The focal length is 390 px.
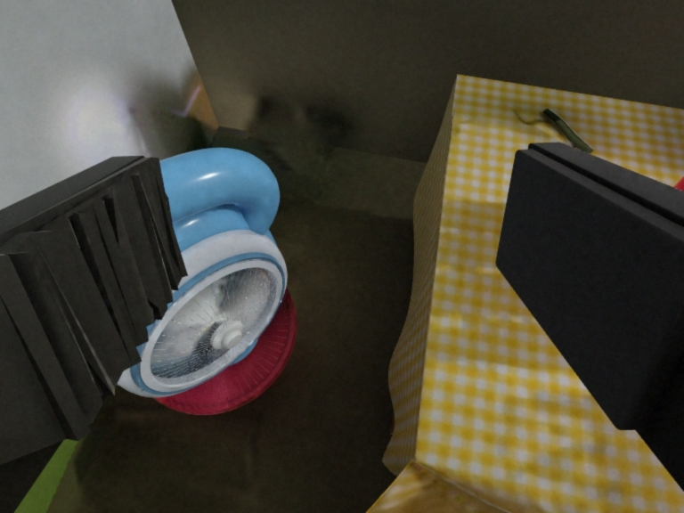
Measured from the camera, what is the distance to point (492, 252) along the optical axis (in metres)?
0.45

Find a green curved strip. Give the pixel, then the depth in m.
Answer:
(579, 146), 0.514 m

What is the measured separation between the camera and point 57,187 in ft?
0.20

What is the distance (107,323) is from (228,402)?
539 millimetres

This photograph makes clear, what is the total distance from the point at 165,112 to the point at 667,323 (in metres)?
0.95

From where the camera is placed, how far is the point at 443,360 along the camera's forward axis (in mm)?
399

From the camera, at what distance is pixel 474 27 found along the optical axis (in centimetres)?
70.9

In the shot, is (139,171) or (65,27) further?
(65,27)

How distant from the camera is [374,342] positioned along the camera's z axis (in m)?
0.83

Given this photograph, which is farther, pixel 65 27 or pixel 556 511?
pixel 65 27

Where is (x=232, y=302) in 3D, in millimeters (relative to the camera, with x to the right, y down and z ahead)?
(-131, 55, 468)

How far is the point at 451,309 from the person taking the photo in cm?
42.3

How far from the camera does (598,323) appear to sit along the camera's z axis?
0.181 ft

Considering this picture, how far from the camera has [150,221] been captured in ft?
0.24

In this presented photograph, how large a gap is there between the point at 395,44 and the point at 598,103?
391 mm

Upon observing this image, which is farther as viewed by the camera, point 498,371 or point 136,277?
point 498,371

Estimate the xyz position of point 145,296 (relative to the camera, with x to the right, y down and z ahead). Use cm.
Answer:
(-3.6, 0.7, 7.2)

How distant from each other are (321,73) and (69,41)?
471mm
